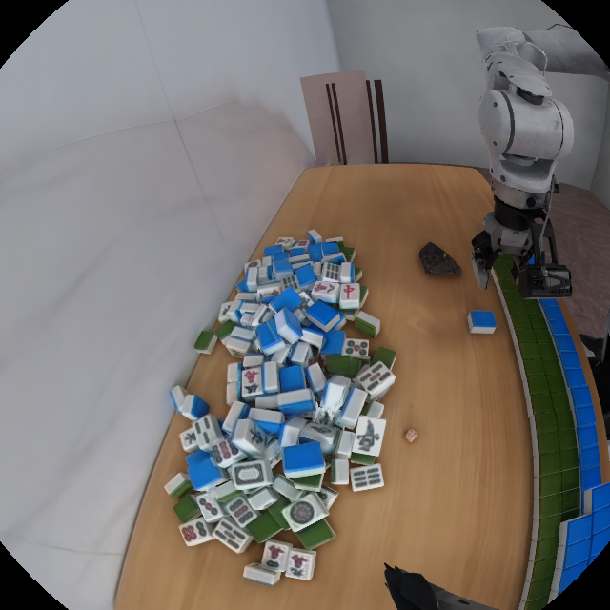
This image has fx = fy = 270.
| depth at the surface at [537, 139] | 15.6cm. |
| distant one of the surface at [304, 516], the mahjong tile at [269, 386] | The mahjong tile at [269, 386]. |
| relative depth the blue tile at [578, 374] wrt the surface at [271, 560] | 4.4cm. |
| the surface at [227, 519] depth | 23.5cm. |
| deeper object, the surface at [498, 207] vs the surface at [275, 579] | The surface at [498, 207]. |
| range the mahjong tile at [269, 386] to the surface at [498, 207] | 37.3cm. |
